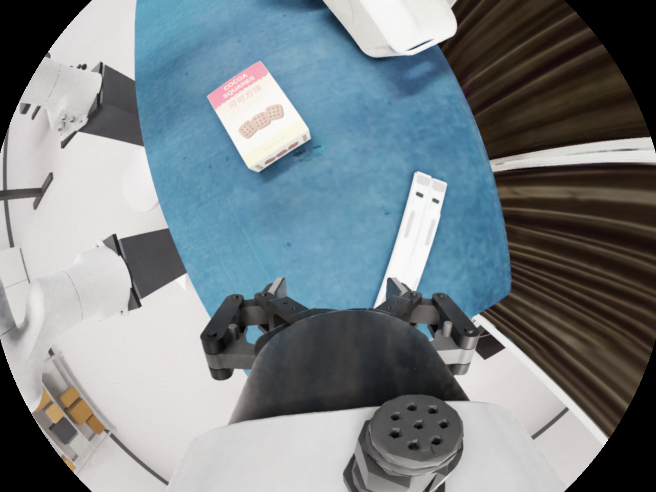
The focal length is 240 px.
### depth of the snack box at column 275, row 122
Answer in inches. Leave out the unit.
11.5

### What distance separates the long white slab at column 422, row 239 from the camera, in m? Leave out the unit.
0.359

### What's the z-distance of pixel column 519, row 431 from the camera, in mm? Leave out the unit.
21

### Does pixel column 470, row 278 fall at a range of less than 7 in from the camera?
no

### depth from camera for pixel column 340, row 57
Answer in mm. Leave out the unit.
315

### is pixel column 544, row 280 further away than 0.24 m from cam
yes

